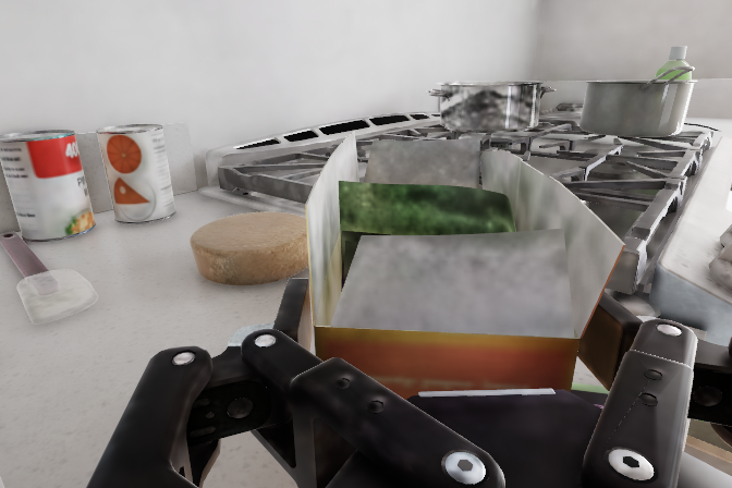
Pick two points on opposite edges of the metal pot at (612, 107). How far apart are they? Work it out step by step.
Physical span ~ 9.6 cm
Edges: (638, 79), (638, 136)
Span in pixels = 136 - 79 = 57 px
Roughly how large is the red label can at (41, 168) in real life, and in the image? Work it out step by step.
Physical span ~ 13.2 cm
Edges: (33, 130), (58, 240)
Span in pixels = sqrt((58 - 33)**2 + (240 - 130)**2) = 113 px
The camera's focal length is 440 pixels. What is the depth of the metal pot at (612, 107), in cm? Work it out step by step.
Distance from the camera = focal length * physical span / span in pixels = 440 * 9.6 / 57 = 74.1 cm
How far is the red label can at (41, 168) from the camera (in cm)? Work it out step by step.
Distance from the camera = focal length * physical span / span in pixels = 440 * 13.2 / 113 = 51.4 cm
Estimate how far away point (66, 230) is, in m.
0.495
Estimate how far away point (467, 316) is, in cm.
11.3
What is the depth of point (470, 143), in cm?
22.6
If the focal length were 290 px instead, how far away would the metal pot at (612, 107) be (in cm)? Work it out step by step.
Distance from the camera = focal length * physical span / span in pixels = 290 * 9.6 / 57 = 48.8 cm
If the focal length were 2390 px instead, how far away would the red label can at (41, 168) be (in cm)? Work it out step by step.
Distance from the camera = focal length * physical span / span in pixels = 2390 * 13.2 / 113 = 279.2 cm
